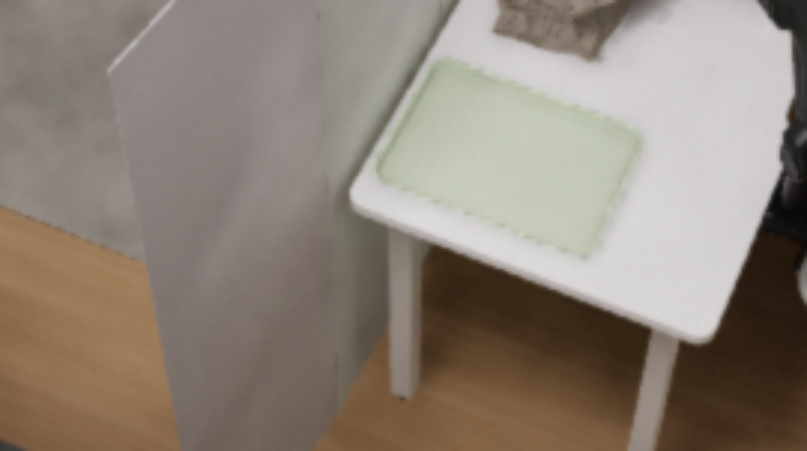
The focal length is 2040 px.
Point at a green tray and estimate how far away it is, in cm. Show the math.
Position in the image: (473, 114)
Edge pixels: (400, 113), (618, 196)
Size in pixels = sqrt((618 - 400)^2 + (196 - 113)^2) = 233 px
Actual size ≈ 36.7 cm
Depth = focal length * actual size / size in pixels = 2040 * 36.7 / 233 = 321.3 cm
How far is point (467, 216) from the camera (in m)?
3.10
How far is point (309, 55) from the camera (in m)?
2.75
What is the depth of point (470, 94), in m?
3.23
